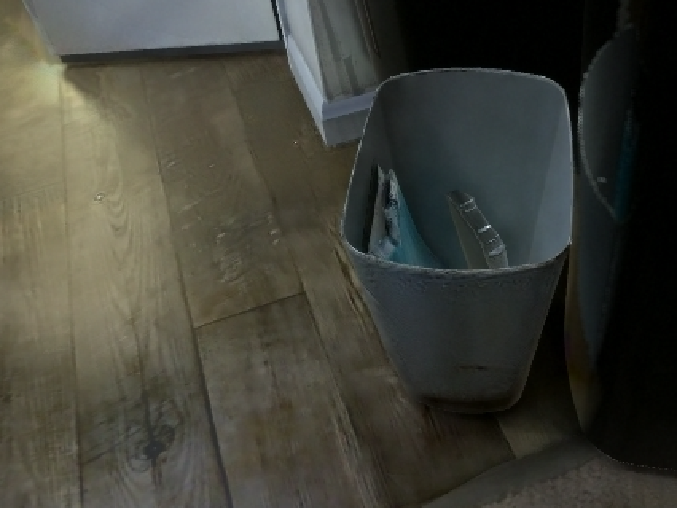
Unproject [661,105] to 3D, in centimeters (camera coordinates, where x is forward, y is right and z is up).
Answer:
(39.9, 19.4, 8.9)

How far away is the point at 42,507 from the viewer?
0.804m

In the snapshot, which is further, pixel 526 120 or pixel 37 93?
pixel 37 93

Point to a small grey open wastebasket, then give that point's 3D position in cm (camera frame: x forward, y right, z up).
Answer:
[408, 131], at (77.8, 8.0, 13.9)

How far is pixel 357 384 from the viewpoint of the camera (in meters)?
0.845

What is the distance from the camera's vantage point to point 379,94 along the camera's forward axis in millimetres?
726

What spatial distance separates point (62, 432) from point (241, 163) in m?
0.494

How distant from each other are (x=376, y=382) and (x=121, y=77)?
0.859m

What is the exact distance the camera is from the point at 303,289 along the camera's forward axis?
0.956 metres

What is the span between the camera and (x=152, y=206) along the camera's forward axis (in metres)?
1.110

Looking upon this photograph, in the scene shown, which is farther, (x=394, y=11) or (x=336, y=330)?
(x=336, y=330)

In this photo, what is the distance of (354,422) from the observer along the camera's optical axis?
0.812 metres

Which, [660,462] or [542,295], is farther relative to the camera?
[660,462]

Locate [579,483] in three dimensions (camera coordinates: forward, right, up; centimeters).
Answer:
(72.2, 25.7, -24.6)

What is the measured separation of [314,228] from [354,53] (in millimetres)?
268

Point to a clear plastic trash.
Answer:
[480,247]

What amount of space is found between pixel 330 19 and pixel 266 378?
19.85 inches

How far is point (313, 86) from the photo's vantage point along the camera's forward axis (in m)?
1.114

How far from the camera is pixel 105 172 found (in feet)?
3.872
